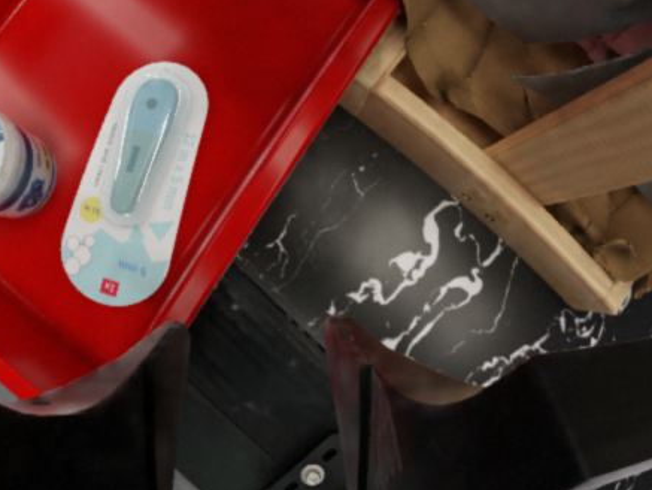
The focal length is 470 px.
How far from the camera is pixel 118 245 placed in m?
0.288

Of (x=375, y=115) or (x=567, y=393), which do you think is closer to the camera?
(x=567, y=393)

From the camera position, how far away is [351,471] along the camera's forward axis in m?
0.111

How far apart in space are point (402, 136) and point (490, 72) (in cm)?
7.3

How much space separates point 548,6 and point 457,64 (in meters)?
0.088

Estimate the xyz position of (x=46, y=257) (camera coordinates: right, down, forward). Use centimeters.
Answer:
(-19.4, 0.8, 28.4)

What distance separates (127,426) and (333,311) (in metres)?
0.228

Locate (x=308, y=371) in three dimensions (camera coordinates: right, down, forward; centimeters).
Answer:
(-1.1, 8.5, 30.7)

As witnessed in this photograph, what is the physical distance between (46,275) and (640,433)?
0.335 meters

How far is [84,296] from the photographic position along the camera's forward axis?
28.6cm

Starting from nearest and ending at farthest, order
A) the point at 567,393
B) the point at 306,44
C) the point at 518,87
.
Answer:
the point at 567,393 → the point at 518,87 → the point at 306,44

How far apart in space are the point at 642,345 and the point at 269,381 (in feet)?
0.941

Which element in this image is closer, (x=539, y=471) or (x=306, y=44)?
(x=539, y=471)

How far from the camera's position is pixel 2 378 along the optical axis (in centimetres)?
20.6

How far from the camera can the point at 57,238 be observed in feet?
0.936

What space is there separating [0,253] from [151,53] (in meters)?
0.184

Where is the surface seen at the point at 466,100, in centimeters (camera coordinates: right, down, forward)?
(9.0, -9.0, 27.6)

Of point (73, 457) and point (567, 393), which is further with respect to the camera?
point (73, 457)

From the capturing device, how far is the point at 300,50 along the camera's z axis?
31.0cm

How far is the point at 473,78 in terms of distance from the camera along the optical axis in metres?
0.265

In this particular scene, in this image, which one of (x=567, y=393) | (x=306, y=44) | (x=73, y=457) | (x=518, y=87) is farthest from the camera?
(x=306, y=44)

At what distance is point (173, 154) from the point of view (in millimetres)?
294

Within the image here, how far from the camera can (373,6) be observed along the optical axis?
9.35 inches
